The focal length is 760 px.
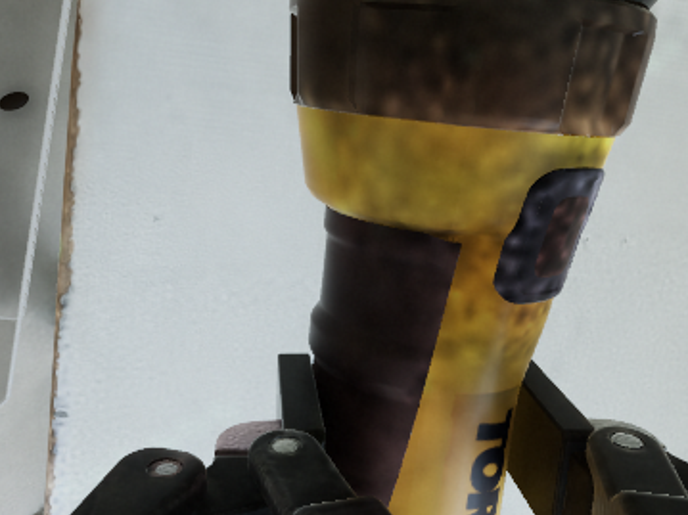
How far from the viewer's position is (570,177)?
0.124 m

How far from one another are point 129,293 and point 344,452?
0.115m

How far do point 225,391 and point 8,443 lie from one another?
30.4cm

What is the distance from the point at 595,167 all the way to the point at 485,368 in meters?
0.039

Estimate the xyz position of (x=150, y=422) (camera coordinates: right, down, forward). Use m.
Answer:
(-0.065, 0.054, 0.248)

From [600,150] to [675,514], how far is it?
58 millimetres

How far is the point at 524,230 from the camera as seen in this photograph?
12.6cm

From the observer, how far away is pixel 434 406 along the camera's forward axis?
13.8 centimetres

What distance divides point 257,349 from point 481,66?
0.160 metres

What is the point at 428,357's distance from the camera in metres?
0.136

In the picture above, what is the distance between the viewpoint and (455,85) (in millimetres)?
115

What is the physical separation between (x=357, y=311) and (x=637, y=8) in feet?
0.221

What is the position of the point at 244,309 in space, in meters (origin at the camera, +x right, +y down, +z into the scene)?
(-0.033, 0.017, 0.248)

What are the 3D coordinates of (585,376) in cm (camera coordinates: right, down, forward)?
(9.2, 4.5, 30.1)

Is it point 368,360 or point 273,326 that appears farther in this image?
point 273,326

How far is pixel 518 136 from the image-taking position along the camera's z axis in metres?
0.119

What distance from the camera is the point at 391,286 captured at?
5.29 inches

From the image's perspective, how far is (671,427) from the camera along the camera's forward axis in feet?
1.056

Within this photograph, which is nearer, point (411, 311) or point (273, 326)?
point (411, 311)

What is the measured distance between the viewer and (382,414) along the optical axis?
139 mm
